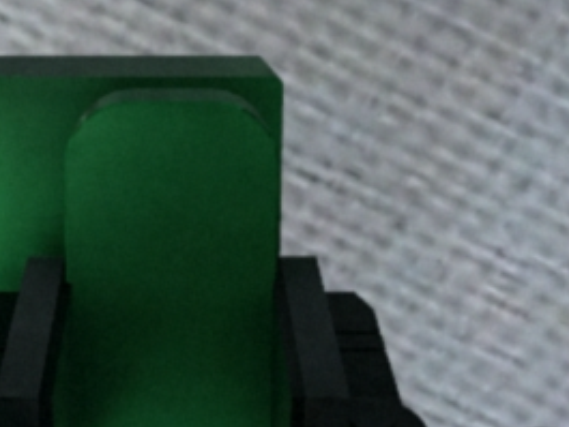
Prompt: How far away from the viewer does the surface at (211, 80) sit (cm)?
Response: 17.9 cm

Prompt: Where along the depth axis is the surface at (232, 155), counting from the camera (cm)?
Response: 16.5 cm

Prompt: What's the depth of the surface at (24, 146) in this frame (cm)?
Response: 17.9 cm

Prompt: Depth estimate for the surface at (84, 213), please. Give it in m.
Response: 0.165 m

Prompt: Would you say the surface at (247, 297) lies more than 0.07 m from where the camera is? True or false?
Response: true

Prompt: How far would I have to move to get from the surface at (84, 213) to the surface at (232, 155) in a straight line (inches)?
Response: 0.8 in

